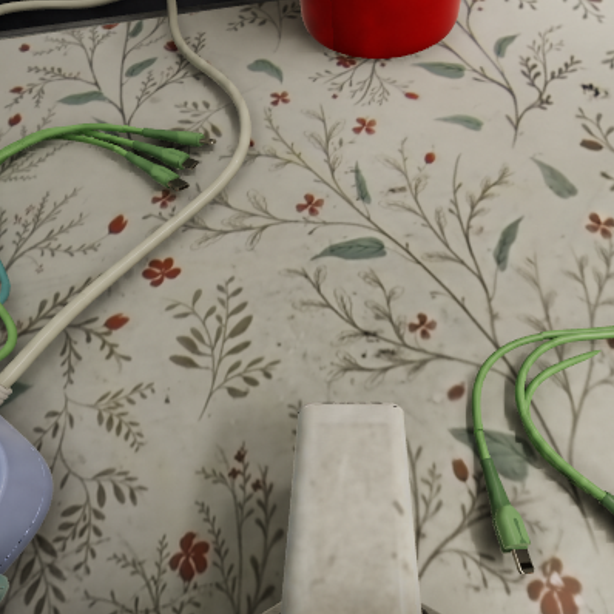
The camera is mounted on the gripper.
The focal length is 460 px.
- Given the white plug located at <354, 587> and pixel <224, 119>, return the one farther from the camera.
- pixel <224, 119>
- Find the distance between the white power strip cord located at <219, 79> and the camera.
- roughly 28.5 cm
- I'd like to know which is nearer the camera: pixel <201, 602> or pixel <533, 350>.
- pixel <201, 602>
